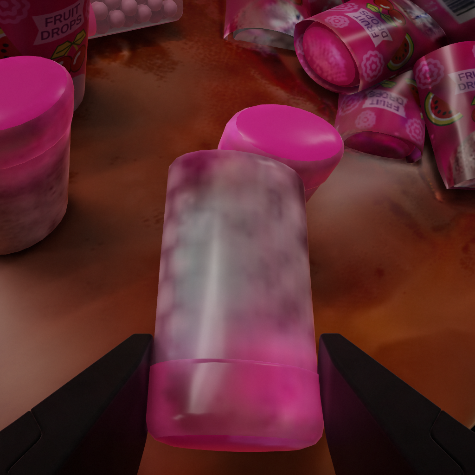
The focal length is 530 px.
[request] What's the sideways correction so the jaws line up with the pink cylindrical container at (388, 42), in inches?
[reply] Close to 2.8in right.
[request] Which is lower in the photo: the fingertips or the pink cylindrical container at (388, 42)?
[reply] In the photo, the fingertips appear lower than the pink cylindrical container at (388, 42).
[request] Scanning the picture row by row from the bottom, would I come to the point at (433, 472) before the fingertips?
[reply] Yes.
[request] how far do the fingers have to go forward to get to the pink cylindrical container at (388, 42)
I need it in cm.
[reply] Roughly 16.2cm.
